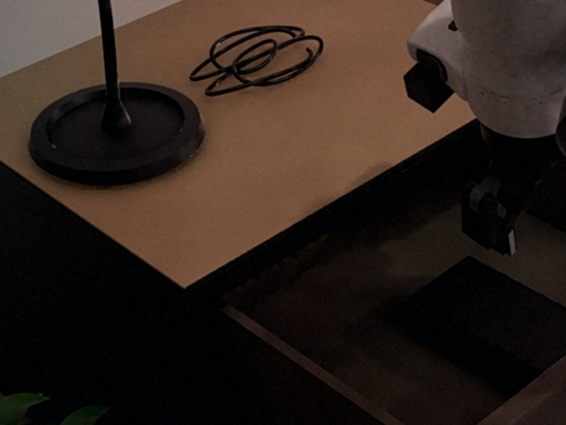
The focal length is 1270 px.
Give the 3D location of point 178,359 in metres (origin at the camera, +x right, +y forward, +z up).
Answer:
(-0.087, 1.059, -0.122)

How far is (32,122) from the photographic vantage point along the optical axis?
3.969 feet

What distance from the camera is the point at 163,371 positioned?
1.091 meters

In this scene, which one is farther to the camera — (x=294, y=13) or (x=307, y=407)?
(x=294, y=13)

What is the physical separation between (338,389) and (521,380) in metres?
0.210

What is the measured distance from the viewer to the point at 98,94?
3.991 ft

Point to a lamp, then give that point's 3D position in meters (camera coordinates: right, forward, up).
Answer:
(60, 142), at (-0.202, 1.153, 0.064)

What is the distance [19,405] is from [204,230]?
0.671 feet

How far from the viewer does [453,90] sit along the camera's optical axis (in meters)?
0.877

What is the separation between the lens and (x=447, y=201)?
4.452 feet

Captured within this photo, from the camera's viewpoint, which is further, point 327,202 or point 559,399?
point 327,202

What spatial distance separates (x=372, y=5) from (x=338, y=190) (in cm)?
35.6

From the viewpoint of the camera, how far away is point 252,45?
1.303m

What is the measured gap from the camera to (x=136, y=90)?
121.8cm

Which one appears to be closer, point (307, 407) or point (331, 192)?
point (307, 407)

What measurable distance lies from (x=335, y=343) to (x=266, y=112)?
0.744 ft

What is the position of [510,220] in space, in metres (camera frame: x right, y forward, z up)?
(0.169, 0.943, -0.006)

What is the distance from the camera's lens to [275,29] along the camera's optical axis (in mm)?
1309
